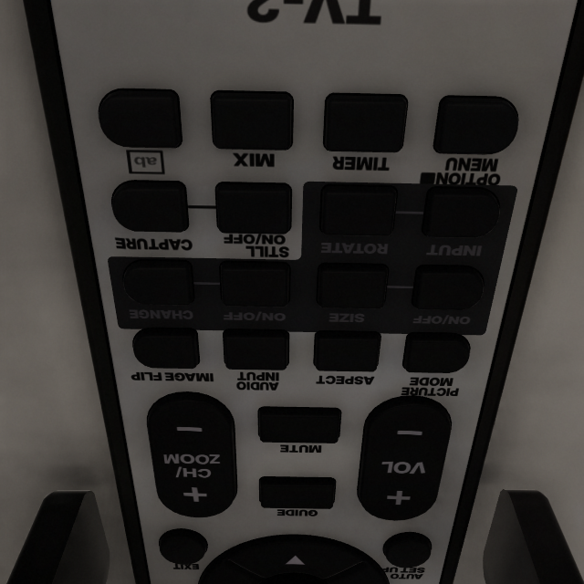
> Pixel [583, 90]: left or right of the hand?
Right!
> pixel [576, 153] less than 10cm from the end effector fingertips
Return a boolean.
true
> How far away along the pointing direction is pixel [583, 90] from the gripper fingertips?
0.5cm from the fingertips.
